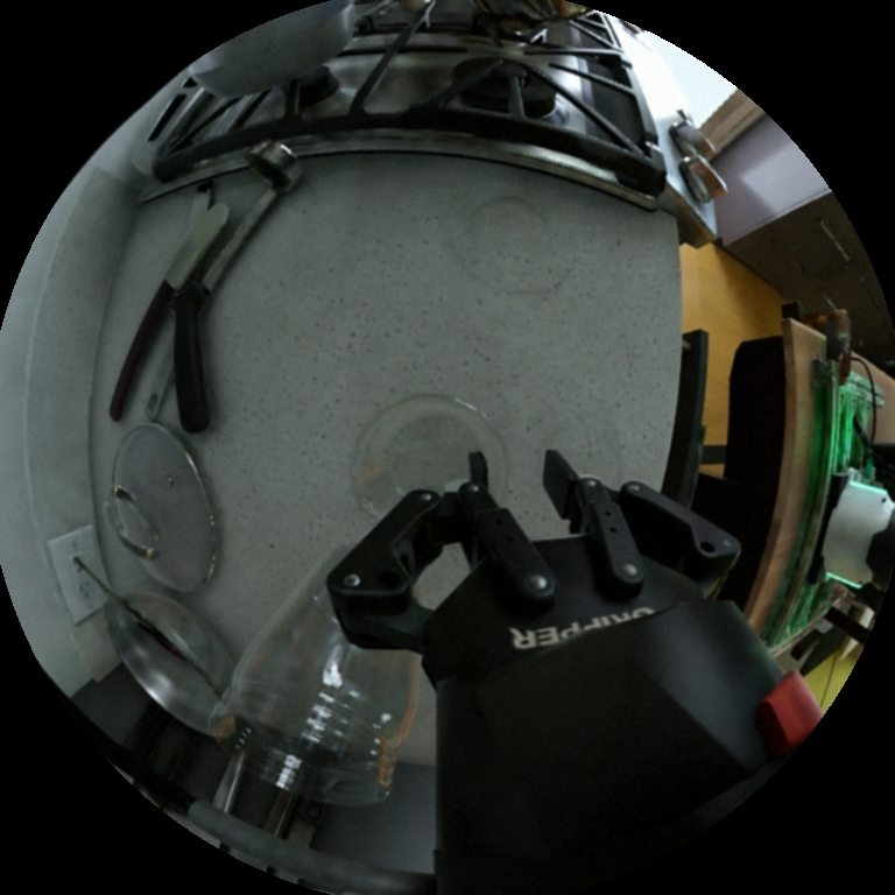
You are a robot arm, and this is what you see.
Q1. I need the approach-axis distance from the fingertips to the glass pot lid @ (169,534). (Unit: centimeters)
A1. 0.5

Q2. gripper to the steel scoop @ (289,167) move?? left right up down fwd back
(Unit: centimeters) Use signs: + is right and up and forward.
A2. [-15.9, +21.8, +7.6]

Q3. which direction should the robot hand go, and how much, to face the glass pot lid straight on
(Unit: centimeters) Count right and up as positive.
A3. [-28.7, -7.6]

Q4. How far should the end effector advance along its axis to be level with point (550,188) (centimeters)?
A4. 10.7

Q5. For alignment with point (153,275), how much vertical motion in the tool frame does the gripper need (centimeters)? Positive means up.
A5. +16.8

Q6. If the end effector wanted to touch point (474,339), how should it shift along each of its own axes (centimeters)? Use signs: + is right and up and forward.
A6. [-1.6, +6.3, +6.9]

